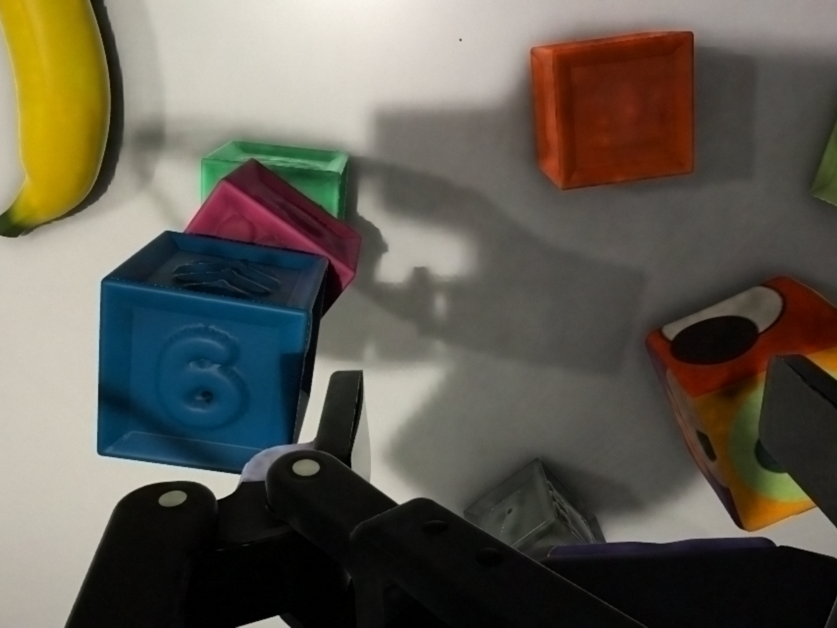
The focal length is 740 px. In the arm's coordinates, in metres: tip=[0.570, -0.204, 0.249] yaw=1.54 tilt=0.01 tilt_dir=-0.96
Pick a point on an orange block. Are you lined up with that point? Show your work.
Orange block: at (586, 85)
Spot straight below the gripper: (478, 203)
Error right in the image ≈ 0.036 m
Error up in the image ≈ 0.056 m
Image right, in the arm's axes = (cos(yaw), sin(yaw)) = (cos(1.54), sin(1.54)) = (0.031, 1.000)
Image up, in the arm's axes = (-sin(yaw), cos(yaw)) = (-1.000, 0.031)
Move = error right · image right + error up · image up = 0.036 · (0.031, 1.000) + 0.056 · (-1.000, 0.031) = (-0.055, 0.038) m
Goal = tip + move = (0.570, -0.204) + (-0.055, 0.038) = (0.515, -0.166) m
Distance to move = √((-0.055)² + 0.038²) = 0.067 m
Lined up (within 0.02 m)? 0.067 ≥ 0.02, so no
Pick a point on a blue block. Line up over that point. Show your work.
Blue block: at (180, 342)
Spot straight below the gripper: (478, 203)
Error right in the image ≈ -0.095 m
Error up in the image ≈ -0.001 m
Image right, in the arm's axes = (cos(yaw), sin(yaw)) = (cos(1.54), sin(1.54)) = (0.031, 1.000)
Image up, in the arm's axes = (-sin(yaw), cos(yaw)) = (-1.000, 0.031)
Move = error right · image right + error up · image up = -0.095 · (0.031, 1.000) + (-0.001) · (-1.000, 0.031) = (-0.002, -0.095) m
Goal = tip + move = (0.570, -0.204) + (-0.002, -0.095) = (0.568, -0.299) m
Distance to move = √((-0.002)² + (-0.095)²) = 0.095 m
Lined up before the move (within 0.02 m)? 0.095 ≥ 0.02, so no
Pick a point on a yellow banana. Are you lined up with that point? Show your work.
Yellow banana: at (57, 108)
Spot straight below the gripper: (478, 203)
Error right in the image ≈ -0.174 m
Error up in the image ≈ 0.051 m
Image right, in the arm's axes = (cos(yaw), sin(yaw)) = (cos(1.54), sin(1.54)) = (0.031, 1.000)
Image up, in the arm's axes = (-sin(yaw), cos(yaw)) = (-1.000, 0.031)
Move = error right · image right + error up · image up = -0.174 · (0.031, 1.000) + 0.051 · (-1.000, 0.031) = (-0.056, -0.172) m
Goal = tip + move = (0.570, -0.204) + (-0.056, -0.172) = (0.514, -0.376) m
Distance to move = √((-0.056)² + (-0.172)²) = 0.181 m
Lined up (within 0.02 m)? 0.181 ≥ 0.02, so no
